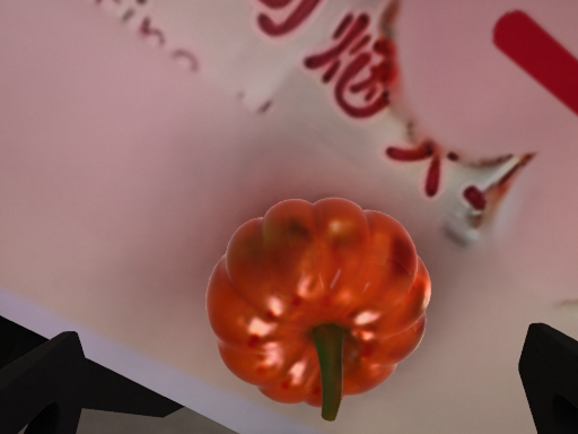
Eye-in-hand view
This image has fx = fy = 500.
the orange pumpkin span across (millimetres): 78
